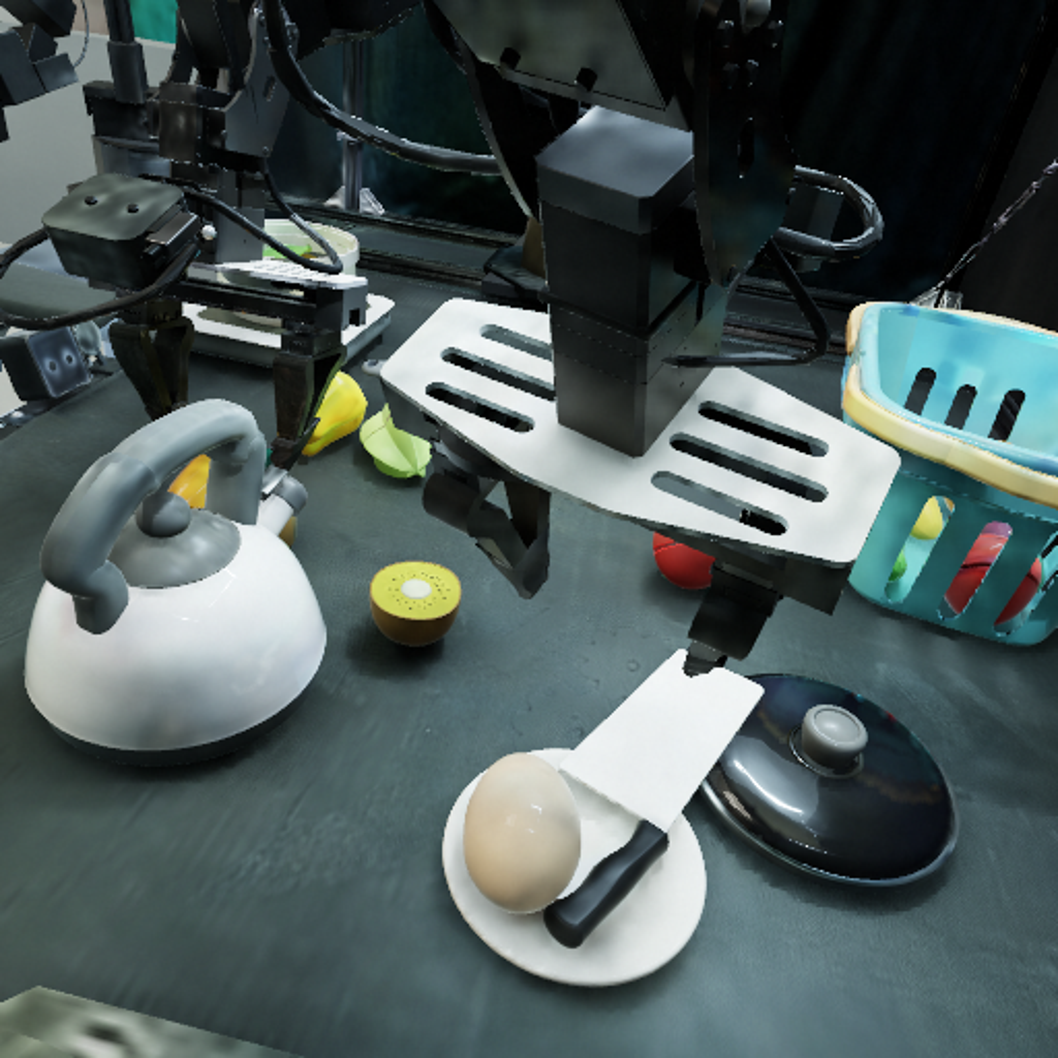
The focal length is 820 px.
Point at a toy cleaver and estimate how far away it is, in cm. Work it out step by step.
Position in the image: (668, 751)
Opposite edges: (566, 757), (673, 823)
Span in pixels = sqrt((673 - 566)^2 + (823 - 757)^2) = 126 px
True span: about 5.1 cm
Depth = focal length * true span / span in pixels = 820 * 5.1 / 126 = 33.2 cm
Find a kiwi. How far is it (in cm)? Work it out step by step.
Position in the image: (422, 594)
Opposite edges: (370, 604), (460, 604)
Span in pixels = 460 - 370 = 90 px
True span: about 4.4 cm
Depth = focal length * true span / span in pixels = 820 * 4.4 / 90 = 40.1 cm
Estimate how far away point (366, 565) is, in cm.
46.9
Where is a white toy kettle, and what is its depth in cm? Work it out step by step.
Position in the image: (104, 647)
Opposite edges: (144, 428), (189, 762)
Span in pixels = sqrt((189 - 144)^2 + (762 - 428)^2) = 337 px
True span: about 13.5 cm
Depth = focal length * true span / span in pixels = 820 * 13.5 / 337 = 32.8 cm
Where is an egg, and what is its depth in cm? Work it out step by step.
Position in the image: (519, 854)
Opposite edges: (521, 752), (521, 912)
Span in pixels = 912 - 752 = 160 px
True span: about 5.6 cm
Depth = focal length * true span / span in pixels = 820 * 5.6 / 160 = 28.7 cm
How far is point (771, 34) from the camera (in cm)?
14.1
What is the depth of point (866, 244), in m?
0.25
